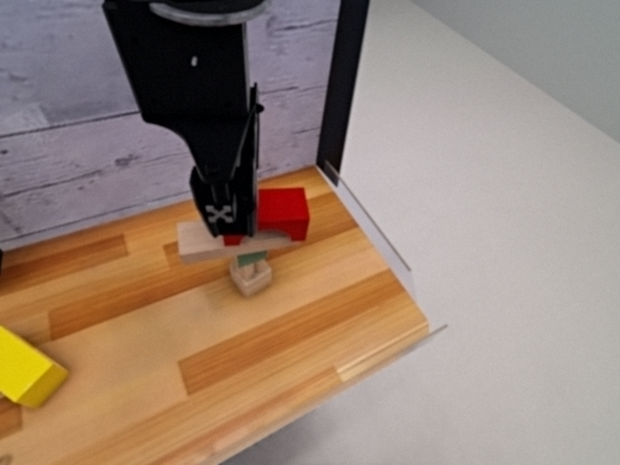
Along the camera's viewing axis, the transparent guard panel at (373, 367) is 28 cm out.
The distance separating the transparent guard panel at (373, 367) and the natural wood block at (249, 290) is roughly 13 cm.
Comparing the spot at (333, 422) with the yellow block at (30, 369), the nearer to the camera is the yellow block at (30, 369).
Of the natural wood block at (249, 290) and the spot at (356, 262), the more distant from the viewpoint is the spot at (356, 262).
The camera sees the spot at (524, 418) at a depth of 96 cm.
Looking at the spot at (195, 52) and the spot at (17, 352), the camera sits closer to the spot at (195, 52).
